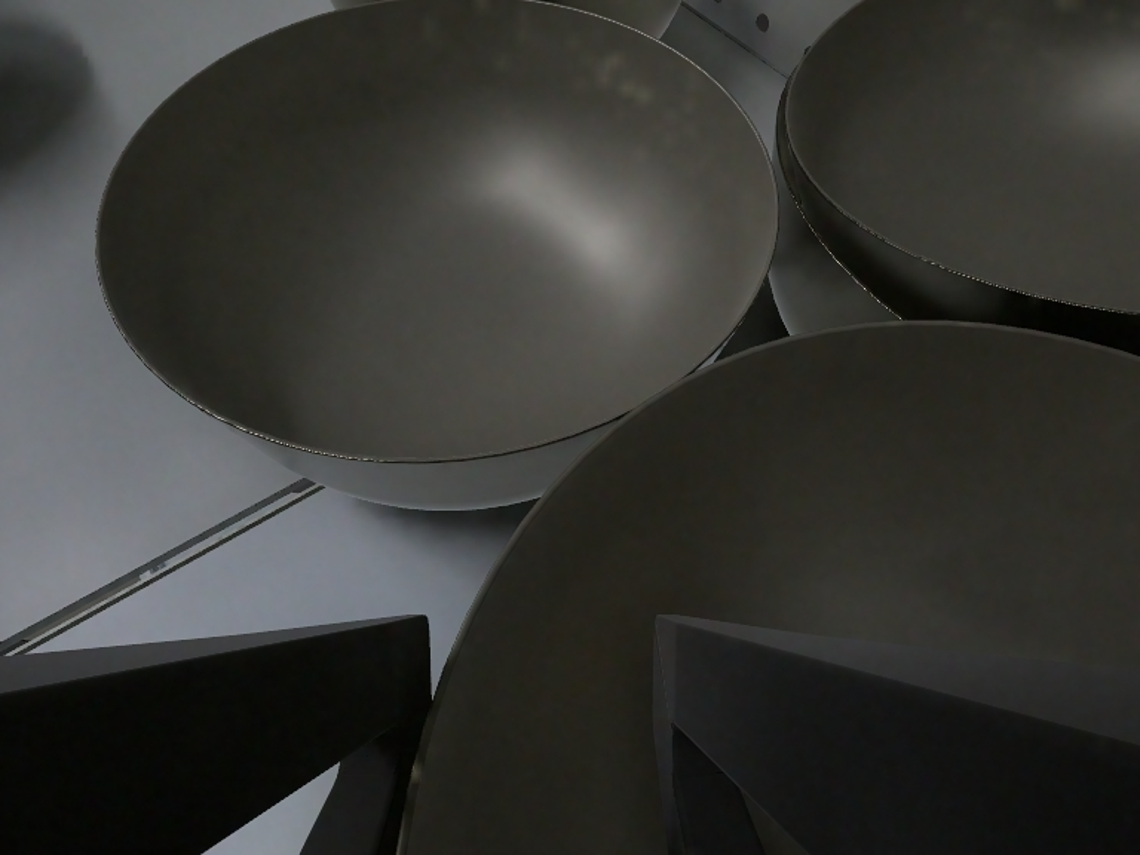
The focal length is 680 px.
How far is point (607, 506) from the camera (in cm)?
9.7
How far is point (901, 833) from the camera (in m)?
0.03
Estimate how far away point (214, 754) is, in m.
0.04
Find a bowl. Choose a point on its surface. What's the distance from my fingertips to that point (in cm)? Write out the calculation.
Where the fingertips would meet: pixel (542, 669), depth ≈ 8.2 cm
Bowl: pixel (253, 251), depth ≈ 15.7 cm
Forward = object depth - fingertip depth = 15.7 - 8.2 = 7.5 cm
Right of the fingertips ≈ -7.0 cm
Down from the fingertips ≈ -7.0 cm
Total distance = √(forward² + right² + down²) = √(7.5² + (-7.0)² + (-7.0)²) = 12.4 cm
